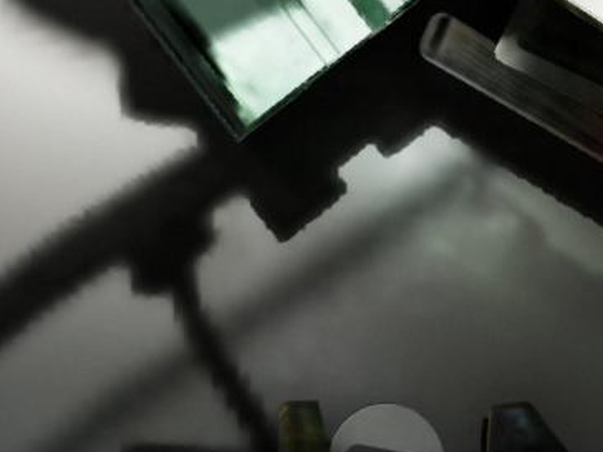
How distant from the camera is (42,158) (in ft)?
0.579

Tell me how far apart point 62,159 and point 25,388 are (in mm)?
41

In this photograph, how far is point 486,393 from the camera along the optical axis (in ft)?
0.606

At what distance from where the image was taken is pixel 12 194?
0.578 ft

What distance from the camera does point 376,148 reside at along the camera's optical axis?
18.1 cm

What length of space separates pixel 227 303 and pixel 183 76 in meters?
0.041

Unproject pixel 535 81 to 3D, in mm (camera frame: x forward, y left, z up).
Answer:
(175, -40, 24)

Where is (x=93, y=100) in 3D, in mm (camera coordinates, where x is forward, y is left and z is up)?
(177, 37, 22)

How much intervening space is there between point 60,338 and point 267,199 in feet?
0.145

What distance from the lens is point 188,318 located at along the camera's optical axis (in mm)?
180

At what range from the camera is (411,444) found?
182 mm

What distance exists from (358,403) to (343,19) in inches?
2.91

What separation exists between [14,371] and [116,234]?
0.031m

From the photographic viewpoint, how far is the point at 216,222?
0.589 ft

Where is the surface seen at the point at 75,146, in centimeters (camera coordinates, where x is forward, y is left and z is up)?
(17.7, 4.0, 1.4)

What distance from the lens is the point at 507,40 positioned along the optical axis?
0.534ft

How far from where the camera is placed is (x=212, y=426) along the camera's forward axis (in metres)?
0.181

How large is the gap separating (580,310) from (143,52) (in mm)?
91
